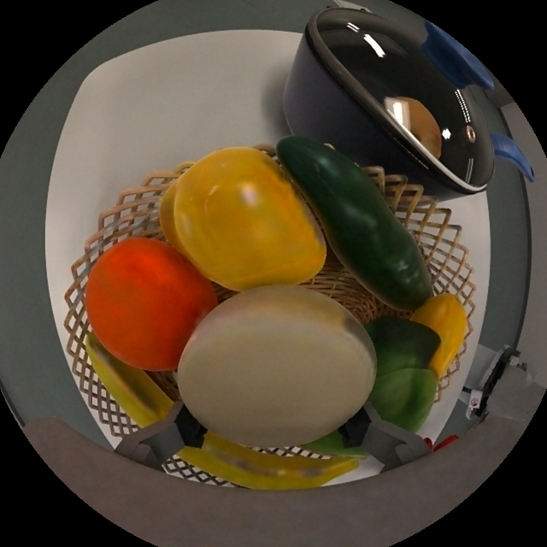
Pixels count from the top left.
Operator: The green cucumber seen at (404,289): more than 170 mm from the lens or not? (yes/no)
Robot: no
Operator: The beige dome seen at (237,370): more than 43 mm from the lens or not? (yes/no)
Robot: yes
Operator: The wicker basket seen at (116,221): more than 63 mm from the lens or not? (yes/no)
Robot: yes
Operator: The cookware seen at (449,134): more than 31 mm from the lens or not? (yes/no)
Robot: yes
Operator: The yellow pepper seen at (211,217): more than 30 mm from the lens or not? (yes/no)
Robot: yes
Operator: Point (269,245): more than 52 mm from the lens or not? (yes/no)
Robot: yes
